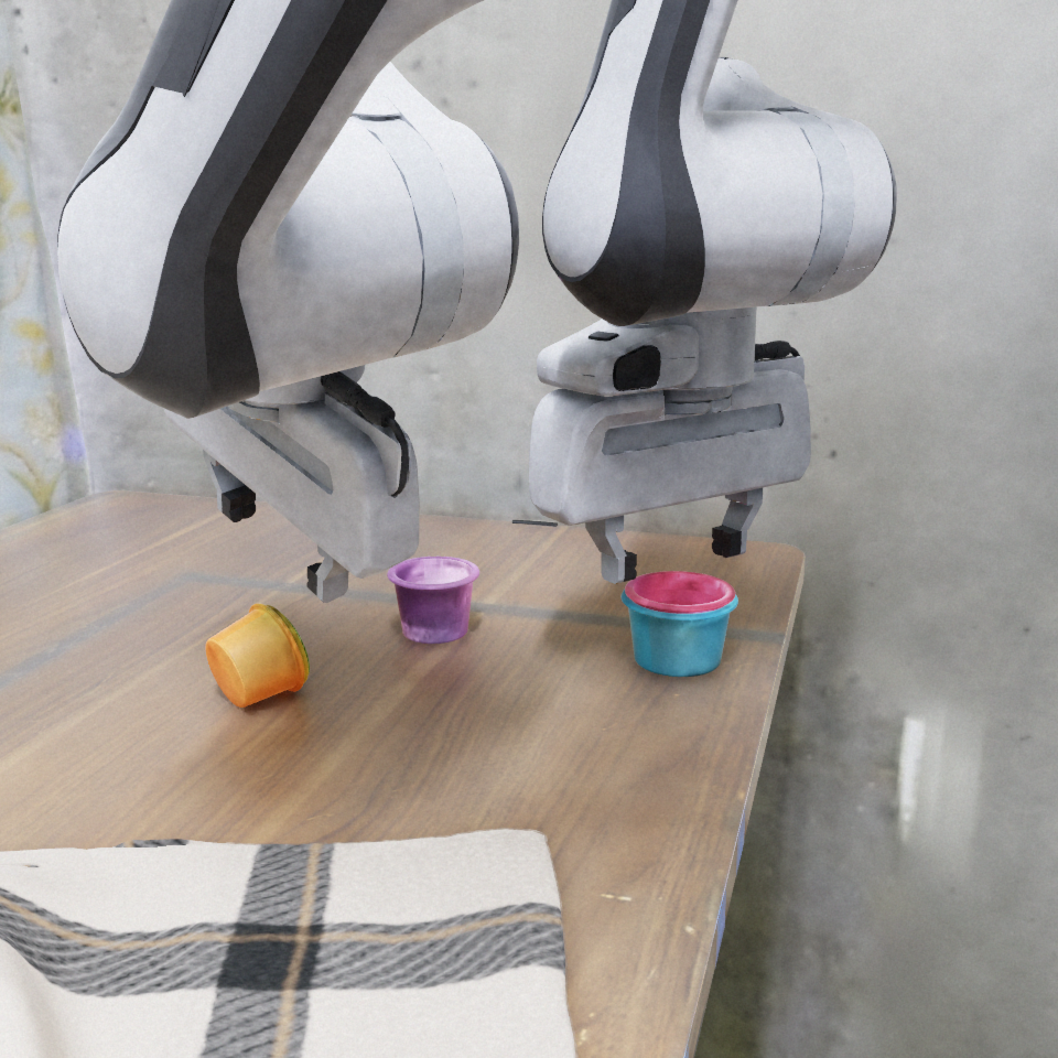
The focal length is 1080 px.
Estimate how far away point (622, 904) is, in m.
0.471
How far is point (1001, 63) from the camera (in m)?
0.797
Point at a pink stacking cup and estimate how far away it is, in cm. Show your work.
Position in the image: (660, 587)
Endpoints: (625, 592), (735, 592)
Size in pixels = 735 - 625 = 110 px
True size ~ 7.0 cm
Depth = focal length * true size / size in pixels = 1080 * 7.0 / 110 = 68.7 cm
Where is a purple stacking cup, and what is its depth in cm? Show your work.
Position in the image: (439, 595)
Endpoints: (396, 600), (471, 600)
Size in pixels = 471 - 396 = 75 px
True size ~ 5.2 cm
Depth = focal length * true size / size in pixels = 1080 * 5.2 / 75 = 74.9 cm
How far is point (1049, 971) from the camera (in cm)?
96.8
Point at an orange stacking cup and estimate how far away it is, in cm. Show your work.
Position in the image: (244, 675)
Endpoints: (235, 621), (272, 695)
Size in pixels = sqrt((272 - 235)**2 + (695 - 621)**2) = 83 px
True size ~ 5.0 cm
Depth = focal length * true size / size in pixels = 1080 * 5.0 / 83 = 65.1 cm
